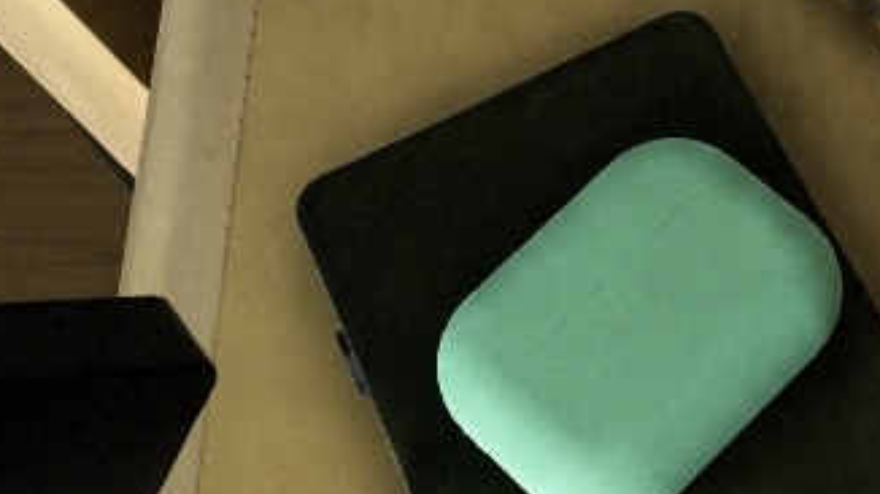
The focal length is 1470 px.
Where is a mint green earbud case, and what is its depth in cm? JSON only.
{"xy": [668, 336], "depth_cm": 21.4}
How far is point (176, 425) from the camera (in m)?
0.095
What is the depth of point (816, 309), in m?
0.217
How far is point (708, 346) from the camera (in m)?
0.213
